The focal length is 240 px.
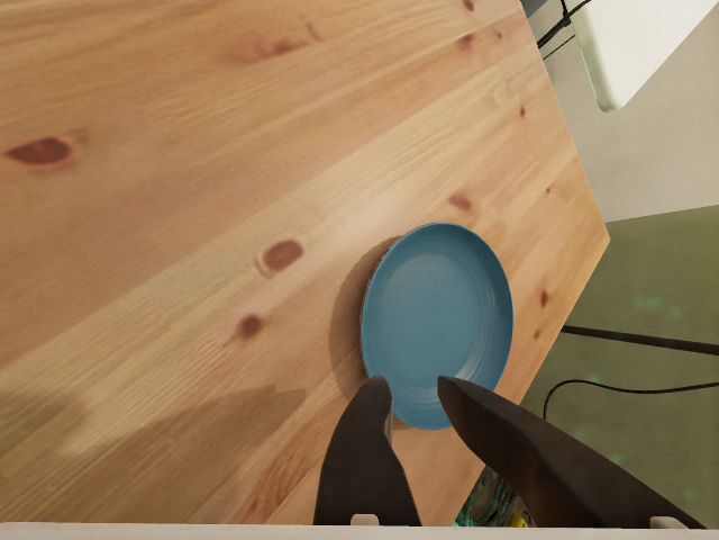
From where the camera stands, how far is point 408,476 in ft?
0.788

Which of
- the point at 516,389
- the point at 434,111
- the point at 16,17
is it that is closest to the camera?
the point at 16,17

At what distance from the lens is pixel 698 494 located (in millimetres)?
537

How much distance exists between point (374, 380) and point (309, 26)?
28.6 cm

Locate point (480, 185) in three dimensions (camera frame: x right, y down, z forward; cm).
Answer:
(15.1, -10.6, 30.3)

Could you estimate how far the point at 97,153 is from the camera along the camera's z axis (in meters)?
0.148

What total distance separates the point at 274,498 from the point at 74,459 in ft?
0.418

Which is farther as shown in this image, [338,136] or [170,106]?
[338,136]

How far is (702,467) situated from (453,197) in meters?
0.884

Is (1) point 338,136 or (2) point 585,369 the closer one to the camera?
(1) point 338,136

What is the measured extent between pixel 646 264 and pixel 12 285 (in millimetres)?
1226

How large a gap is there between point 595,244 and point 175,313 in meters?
0.615

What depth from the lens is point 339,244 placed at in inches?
8.53

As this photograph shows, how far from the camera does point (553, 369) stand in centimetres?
84.1

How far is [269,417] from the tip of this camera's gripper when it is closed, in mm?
119

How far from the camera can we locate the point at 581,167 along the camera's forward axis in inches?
16.56

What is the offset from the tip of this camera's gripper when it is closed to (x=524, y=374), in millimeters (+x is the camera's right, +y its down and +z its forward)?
(194, 75, 190)

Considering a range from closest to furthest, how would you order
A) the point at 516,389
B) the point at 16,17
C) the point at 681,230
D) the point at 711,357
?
the point at 16,17 < the point at 516,389 < the point at 711,357 < the point at 681,230

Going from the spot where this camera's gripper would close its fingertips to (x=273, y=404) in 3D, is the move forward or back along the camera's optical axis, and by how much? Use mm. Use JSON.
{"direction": "forward", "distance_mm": 49}

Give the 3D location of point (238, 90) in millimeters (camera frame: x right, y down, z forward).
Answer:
(-92, -136, 185)

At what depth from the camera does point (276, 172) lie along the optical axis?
19.5cm

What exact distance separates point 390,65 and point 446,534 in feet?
1.073

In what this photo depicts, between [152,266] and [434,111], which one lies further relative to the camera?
[434,111]

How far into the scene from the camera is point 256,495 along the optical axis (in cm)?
18.0

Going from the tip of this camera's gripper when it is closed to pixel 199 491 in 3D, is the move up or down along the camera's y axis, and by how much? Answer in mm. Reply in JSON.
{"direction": "down", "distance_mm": 85}

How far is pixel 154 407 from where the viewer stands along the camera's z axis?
15.6 cm

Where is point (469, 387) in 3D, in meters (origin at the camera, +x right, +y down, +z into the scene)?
(0.050, 0.054, 0.111)
